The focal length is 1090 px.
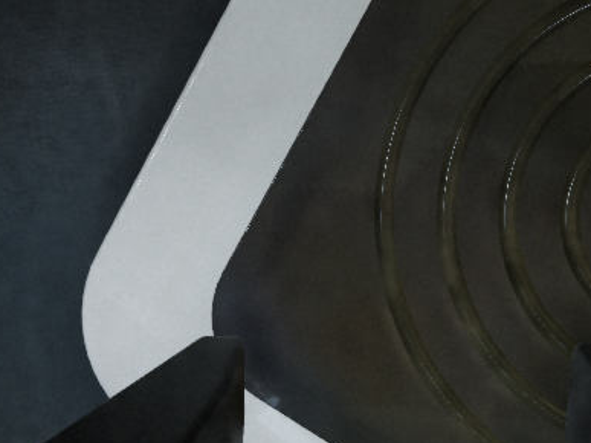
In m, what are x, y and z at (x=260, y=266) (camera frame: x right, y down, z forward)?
(-0.006, 0.007, 0.174)

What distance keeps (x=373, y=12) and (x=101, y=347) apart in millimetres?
70

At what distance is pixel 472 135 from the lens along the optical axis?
16.4 centimetres

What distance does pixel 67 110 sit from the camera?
21.7 cm

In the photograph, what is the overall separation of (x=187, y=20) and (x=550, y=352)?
3.74 inches

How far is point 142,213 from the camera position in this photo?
0.178m

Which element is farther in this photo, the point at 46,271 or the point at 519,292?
the point at 46,271

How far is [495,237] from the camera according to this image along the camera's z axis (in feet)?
0.539

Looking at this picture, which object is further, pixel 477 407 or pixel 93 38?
pixel 93 38

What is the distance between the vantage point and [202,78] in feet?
0.572

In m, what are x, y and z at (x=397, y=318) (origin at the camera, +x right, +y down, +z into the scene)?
(0.016, 0.015, 0.169)

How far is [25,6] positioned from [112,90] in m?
0.025

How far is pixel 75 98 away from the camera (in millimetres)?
216

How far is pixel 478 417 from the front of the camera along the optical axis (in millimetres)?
167

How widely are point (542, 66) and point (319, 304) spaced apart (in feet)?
0.165

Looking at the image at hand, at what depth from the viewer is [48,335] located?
221 mm

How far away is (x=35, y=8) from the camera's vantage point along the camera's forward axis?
0.217m

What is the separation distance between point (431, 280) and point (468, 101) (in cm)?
2.8

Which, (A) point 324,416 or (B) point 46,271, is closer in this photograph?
(A) point 324,416

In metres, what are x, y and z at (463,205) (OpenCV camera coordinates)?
(0.026, -0.002, 0.165)
